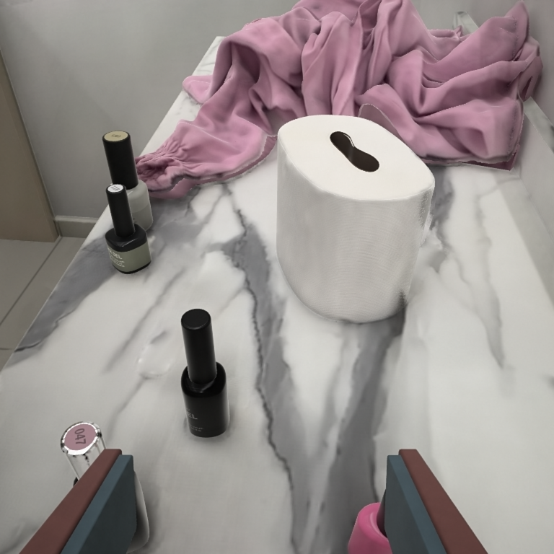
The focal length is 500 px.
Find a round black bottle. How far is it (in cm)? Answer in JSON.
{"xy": [210, 414], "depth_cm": 28.5}
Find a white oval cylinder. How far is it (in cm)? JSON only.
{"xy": [334, 228], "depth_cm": 32.4}
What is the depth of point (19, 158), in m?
1.634
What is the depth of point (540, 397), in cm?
32.7
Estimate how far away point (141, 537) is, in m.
0.244
